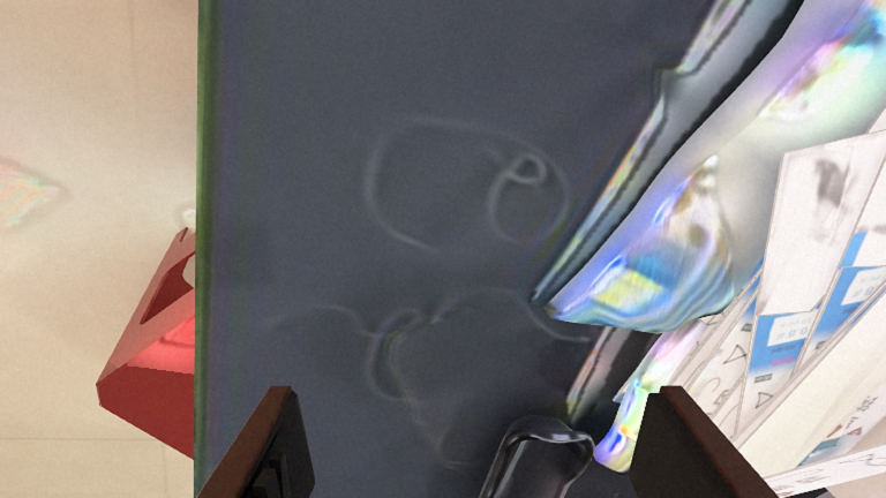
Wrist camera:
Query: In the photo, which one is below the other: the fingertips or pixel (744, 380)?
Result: the fingertips
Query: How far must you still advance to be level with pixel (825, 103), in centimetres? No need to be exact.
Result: 10 centimetres
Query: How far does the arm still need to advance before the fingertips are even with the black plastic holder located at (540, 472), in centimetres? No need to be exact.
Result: 12 centimetres
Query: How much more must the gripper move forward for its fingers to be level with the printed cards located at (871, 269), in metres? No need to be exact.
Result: 0.09 metres
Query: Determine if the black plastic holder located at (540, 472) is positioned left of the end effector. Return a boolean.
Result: false
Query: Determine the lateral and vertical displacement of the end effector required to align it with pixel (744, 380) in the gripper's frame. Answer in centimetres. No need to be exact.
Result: right: 15 centimetres, down: 7 centimetres
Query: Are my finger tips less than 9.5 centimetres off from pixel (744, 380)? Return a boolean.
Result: false
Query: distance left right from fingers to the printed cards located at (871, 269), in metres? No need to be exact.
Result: right: 0.18 metres
